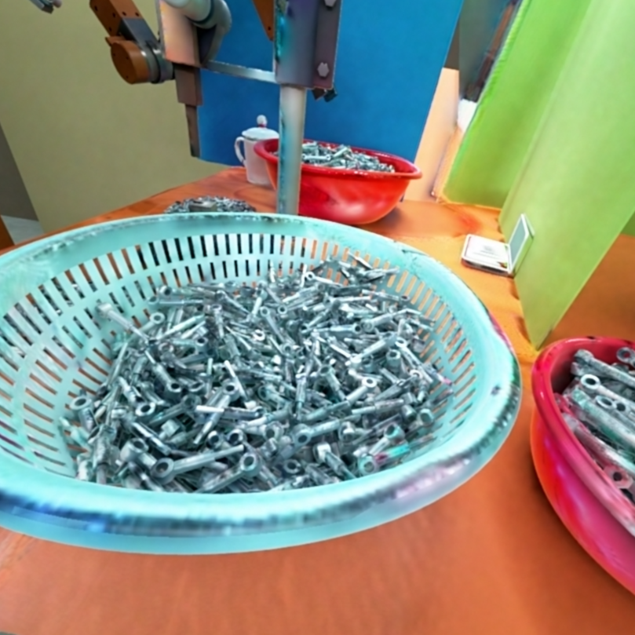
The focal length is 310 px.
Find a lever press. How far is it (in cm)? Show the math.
Position in the image: (297, 34)
Opposite edges: (174, 68), (334, 68)
Span in the image = 334 − 174 = 160 px
Real span ≈ 15.8 cm
Distance from the camera = focal length × real span ÷ span in the image = 310 × 15.8 ÷ 160 = 30.6 cm
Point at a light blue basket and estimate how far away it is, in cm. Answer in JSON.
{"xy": [197, 520], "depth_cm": 7.9}
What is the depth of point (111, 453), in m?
0.153
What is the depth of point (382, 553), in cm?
16.8
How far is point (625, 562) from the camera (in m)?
0.149
